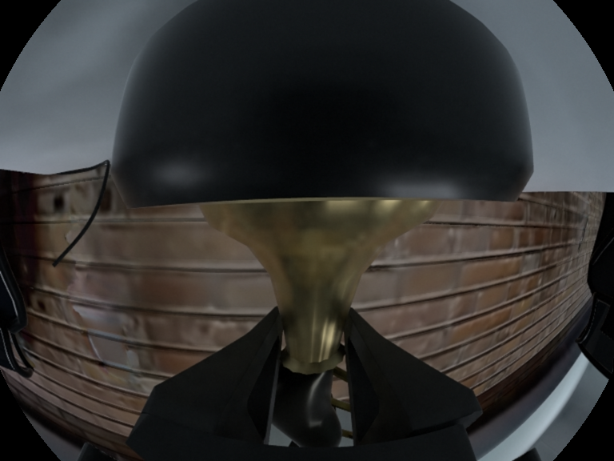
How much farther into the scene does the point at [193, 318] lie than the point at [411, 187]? 0.235 m
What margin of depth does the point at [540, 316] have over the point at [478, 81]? 0.409 m
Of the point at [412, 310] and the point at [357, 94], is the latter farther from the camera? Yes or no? No
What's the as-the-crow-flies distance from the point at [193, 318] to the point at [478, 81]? 0.319 m
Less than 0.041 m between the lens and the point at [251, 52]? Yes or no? Yes
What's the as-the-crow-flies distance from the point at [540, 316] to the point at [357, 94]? 0.880 m
